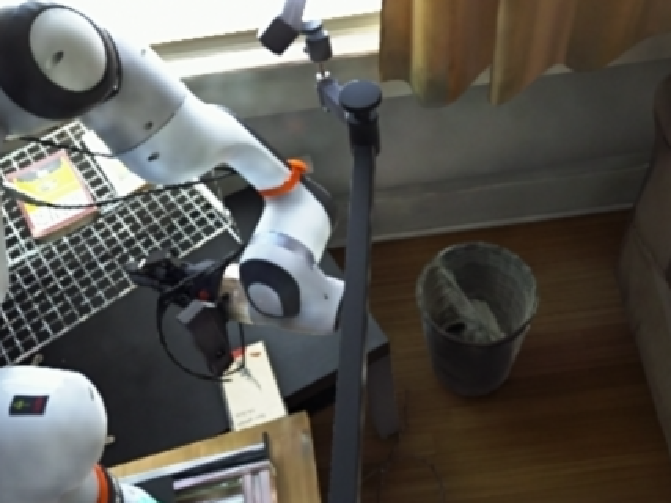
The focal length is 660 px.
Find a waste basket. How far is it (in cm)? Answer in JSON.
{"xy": [459, 293], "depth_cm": 171.6}
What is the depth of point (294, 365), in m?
1.303
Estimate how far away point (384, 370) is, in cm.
139.4
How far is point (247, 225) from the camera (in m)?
1.536
